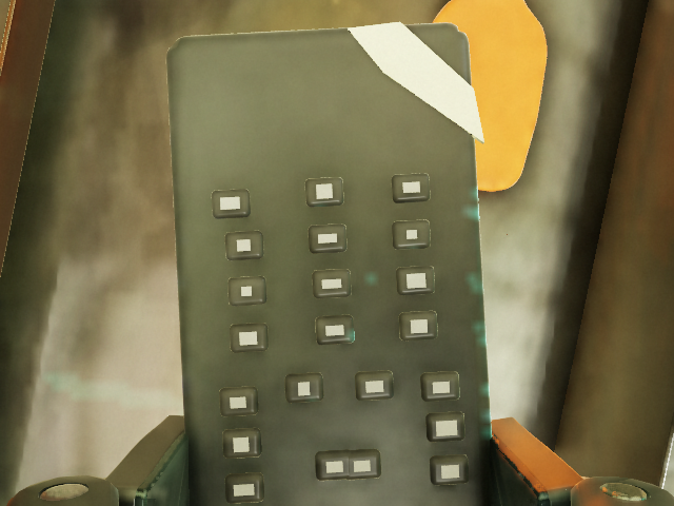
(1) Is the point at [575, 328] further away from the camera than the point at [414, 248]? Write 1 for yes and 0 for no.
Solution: 1
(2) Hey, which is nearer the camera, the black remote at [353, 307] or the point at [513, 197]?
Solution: black remote at [353, 307]
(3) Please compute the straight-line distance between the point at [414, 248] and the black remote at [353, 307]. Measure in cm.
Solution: 1.4
